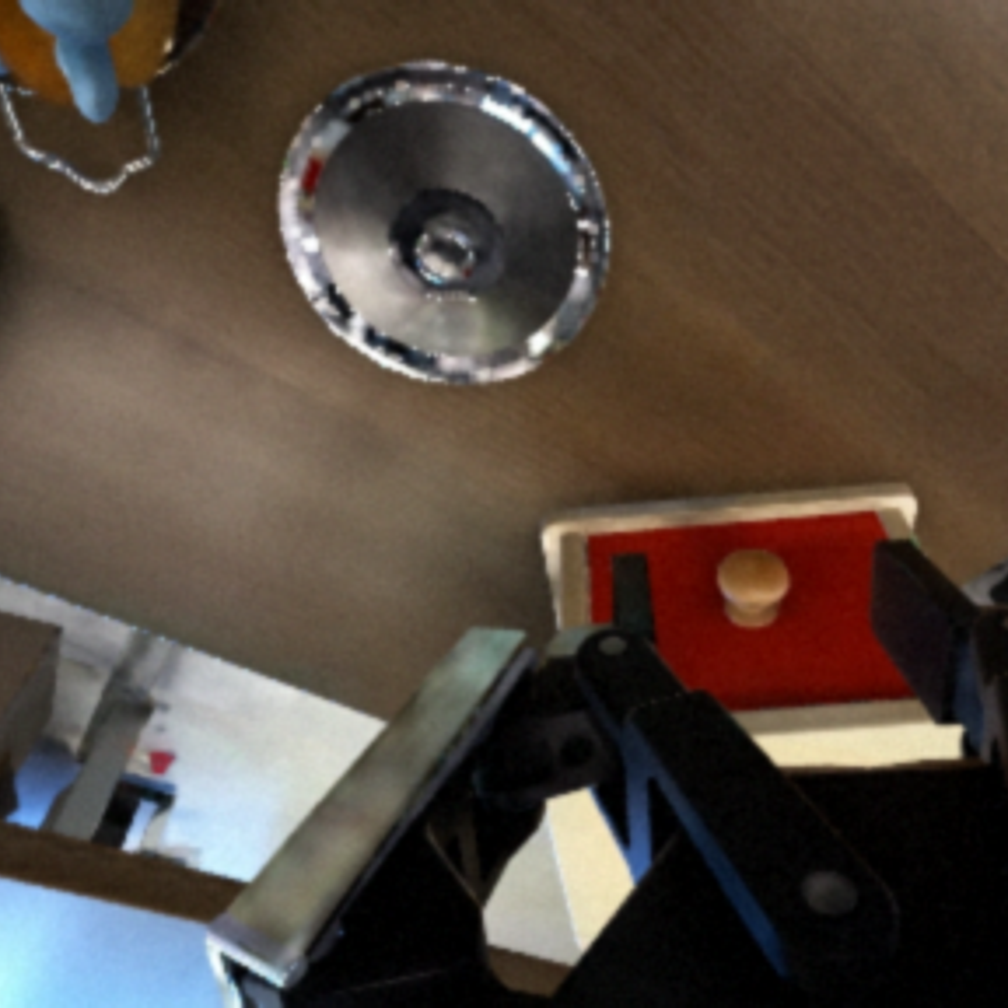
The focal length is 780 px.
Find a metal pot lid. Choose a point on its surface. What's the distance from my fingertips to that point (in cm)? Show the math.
Where the fingertips would meet: at (755, 582), depth: about 17.1 cm
Metal pot lid: at (502, 204), depth: about 22.8 cm
Forward = object depth - fingertip depth = 22.8 - 17.1 = 5.7 cm
Right of the fingertips: about -6.3 cm
Down from the fingertips: about -10.5 cm
Straight-line distance = sqrt(forward^2 + right^2 + down^2) = sqrt(5.7^2 + (-6.3)^2 + (-10.5)^2) = 13.5 cm
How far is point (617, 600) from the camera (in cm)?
14.4
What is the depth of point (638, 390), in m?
0.276
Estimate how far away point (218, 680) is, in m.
1.500
